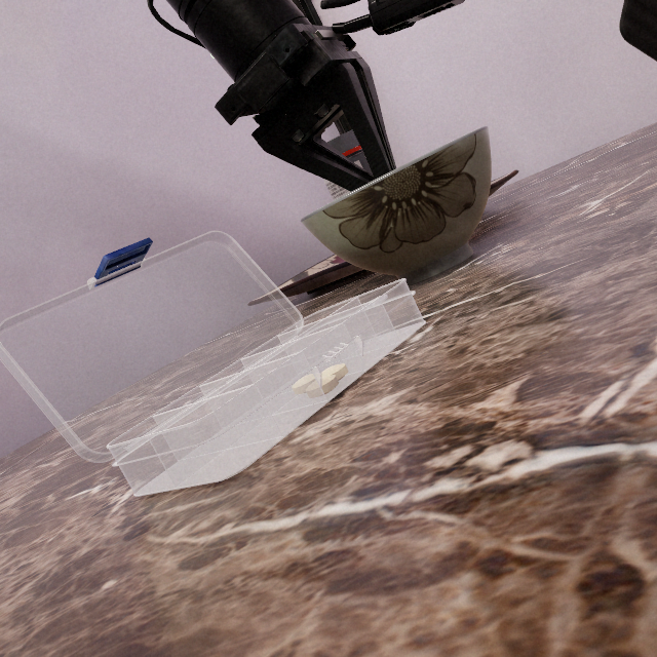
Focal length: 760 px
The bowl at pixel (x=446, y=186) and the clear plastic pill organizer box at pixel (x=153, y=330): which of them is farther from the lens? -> Of the bowl at pixel (x=446, y=186) and the clear plastic pill organizer box at pixel (x=153, y=330), the one with the larger depth is the bowl.
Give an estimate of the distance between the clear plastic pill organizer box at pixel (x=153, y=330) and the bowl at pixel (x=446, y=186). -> The real-world distance between the clear plastic pill organizer box at pixel (x=153, y=330) and the bowl at pixel (x=446, y=186) is approximately 6.9 in.
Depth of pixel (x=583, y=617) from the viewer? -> Pixel (x=583, y=617) is at a depth of 3.6 in.
